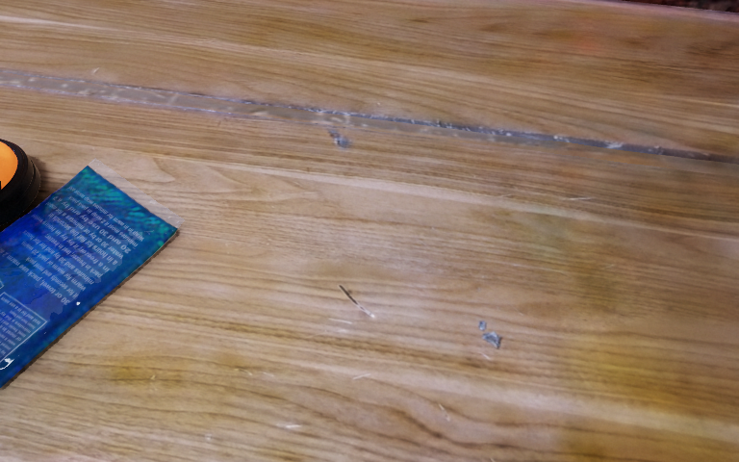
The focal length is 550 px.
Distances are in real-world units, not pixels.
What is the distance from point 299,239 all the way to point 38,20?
1.452 feet

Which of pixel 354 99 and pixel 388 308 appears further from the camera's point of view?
pixel 354 99

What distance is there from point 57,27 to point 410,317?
53.1 cm

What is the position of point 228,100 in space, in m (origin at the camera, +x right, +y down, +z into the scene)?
(-0.144, -0.134, 0.568)

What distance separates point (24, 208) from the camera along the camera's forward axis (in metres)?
0.479

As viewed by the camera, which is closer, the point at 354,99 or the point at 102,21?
the point at 354,99

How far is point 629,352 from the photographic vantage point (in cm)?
41.6

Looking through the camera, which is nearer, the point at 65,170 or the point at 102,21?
the point at 65,170

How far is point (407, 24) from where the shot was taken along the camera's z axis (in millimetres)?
645

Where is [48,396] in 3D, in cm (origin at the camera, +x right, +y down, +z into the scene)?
(-22.7, 11.7, 39.3)

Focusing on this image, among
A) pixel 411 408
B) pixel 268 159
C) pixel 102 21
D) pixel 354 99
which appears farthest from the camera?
pixel 102 21

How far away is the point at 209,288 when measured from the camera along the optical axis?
443 millimetres

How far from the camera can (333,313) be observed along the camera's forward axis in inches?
17.01

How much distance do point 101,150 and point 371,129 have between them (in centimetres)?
25.9

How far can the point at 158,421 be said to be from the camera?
1.258 ft

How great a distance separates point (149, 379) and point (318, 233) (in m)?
0.173

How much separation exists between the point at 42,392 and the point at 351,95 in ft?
1.241

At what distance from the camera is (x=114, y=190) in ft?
1.617

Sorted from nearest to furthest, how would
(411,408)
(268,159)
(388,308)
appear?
1. (411,408)
2. (388,308)
3. (268,159)

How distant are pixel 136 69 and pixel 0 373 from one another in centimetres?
34.0

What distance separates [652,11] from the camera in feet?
2.185

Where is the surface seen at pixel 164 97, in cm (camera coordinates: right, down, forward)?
(-21.1, -13.7, 56.9)

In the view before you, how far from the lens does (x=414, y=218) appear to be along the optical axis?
486 mm
